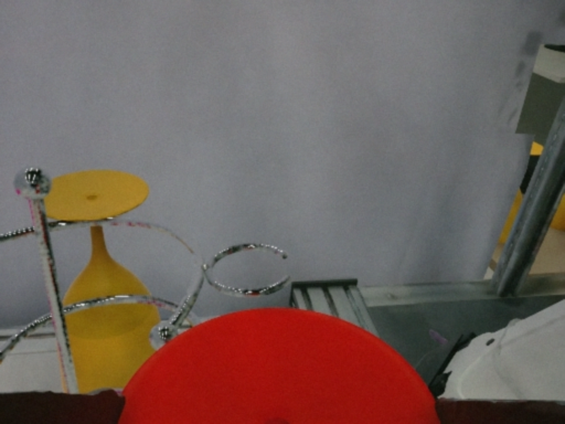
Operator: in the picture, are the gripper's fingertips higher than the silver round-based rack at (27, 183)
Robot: No.
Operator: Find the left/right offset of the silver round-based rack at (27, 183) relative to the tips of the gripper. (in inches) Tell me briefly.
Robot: Maybe 4 inches to the left.
